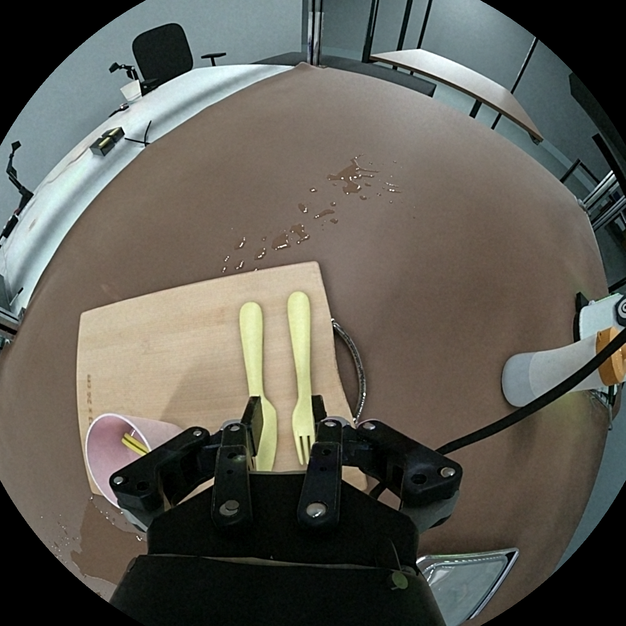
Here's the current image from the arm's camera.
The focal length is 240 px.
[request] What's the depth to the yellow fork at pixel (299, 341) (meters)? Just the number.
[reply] 0.22
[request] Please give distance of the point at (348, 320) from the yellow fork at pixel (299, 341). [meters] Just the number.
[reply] 0.06
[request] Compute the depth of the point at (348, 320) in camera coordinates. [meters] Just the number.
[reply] 0.26
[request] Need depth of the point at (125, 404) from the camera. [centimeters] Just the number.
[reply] 20
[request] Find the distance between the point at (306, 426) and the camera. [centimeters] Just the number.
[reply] 20
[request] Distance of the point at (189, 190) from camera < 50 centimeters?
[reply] yes
